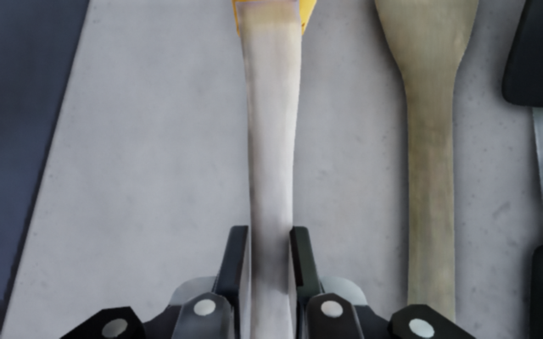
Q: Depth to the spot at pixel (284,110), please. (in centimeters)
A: Roughly 10.4 centimeters.
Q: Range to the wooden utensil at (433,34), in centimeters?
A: Roughly 14.4 centimeters.
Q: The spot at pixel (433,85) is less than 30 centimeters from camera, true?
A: Yes.
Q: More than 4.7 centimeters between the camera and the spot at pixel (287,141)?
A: Yes.
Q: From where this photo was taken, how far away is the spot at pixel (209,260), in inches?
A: Roughly 6.2 inches.
